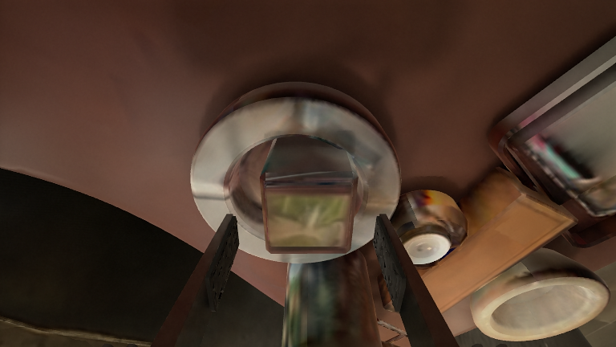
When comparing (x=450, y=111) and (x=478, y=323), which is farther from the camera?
(x=478, y=323)

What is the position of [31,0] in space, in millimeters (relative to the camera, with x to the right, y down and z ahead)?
(-168, -105, 169)

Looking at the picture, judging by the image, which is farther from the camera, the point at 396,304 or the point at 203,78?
the point at 203,78

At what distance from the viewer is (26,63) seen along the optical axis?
190 millimetres

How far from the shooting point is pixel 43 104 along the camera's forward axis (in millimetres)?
206

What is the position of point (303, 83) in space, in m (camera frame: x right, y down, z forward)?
(-0.003, -0.061, 0.188)

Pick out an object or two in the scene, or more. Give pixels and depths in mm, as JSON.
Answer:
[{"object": "long wooden case", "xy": [513, 229], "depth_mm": 221}, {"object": "cream bowl", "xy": [547, 280], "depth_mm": 236}, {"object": "little picture box", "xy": [291, 178], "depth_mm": 161}]

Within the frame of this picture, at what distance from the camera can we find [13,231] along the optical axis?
44.0 cm

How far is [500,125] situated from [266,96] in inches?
6.69

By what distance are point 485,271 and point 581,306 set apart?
112 mm

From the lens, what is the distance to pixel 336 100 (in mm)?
172

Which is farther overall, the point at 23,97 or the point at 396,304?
the point at 23,97

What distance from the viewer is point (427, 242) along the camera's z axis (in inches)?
9.02

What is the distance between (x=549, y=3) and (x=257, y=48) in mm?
181

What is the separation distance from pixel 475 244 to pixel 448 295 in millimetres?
74

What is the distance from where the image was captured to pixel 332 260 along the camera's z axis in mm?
263

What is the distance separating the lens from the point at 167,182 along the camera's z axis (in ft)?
0.81

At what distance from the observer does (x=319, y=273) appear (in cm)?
25.3
